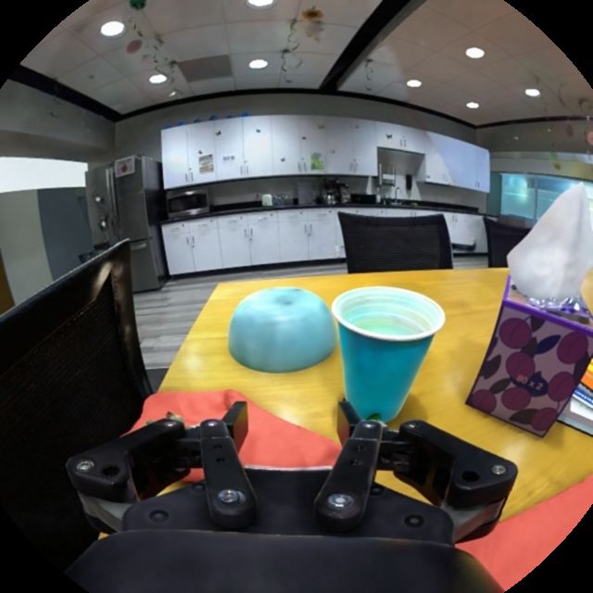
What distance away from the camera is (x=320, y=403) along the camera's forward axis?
0.252 m

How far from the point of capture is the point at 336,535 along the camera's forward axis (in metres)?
0.037

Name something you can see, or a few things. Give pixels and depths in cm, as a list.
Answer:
- purple tissue box (521, 350): 16.0 cm
- light blue bowl (262, 339): 30.0 cm
- teal cup (384, 379): 18.3 cm

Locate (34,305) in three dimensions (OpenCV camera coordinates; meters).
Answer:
(-0.229, 0.008, 0.131)

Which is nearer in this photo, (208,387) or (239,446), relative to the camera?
(239,446)

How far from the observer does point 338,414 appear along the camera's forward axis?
0.133 meters

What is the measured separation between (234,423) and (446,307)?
476 mm

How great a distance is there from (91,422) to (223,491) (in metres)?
0.356

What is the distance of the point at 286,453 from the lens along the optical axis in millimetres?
168

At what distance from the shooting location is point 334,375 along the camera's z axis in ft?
0.963

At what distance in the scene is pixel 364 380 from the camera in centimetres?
19.2

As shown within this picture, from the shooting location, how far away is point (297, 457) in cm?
16.4

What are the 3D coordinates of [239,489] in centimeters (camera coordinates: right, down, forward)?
(-1.4, 4.7, 4.7)

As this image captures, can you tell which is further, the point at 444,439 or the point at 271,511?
the point at 444,439

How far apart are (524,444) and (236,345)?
1.209ft

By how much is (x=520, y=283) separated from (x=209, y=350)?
403 millimetres

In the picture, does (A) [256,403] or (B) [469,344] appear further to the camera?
(B) [469,344]

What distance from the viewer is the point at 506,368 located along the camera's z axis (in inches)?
6.85
